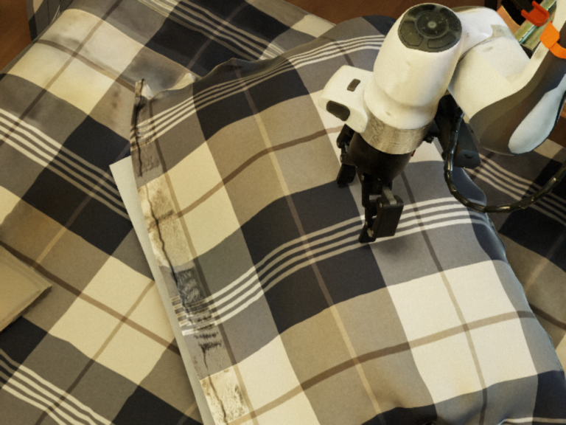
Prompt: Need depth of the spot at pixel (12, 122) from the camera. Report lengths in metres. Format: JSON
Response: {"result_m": 2.74}

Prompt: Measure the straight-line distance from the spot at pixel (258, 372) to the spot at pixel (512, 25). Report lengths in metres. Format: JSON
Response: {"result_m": 0.70}

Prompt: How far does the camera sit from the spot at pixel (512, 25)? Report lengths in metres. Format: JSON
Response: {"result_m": 2.74}

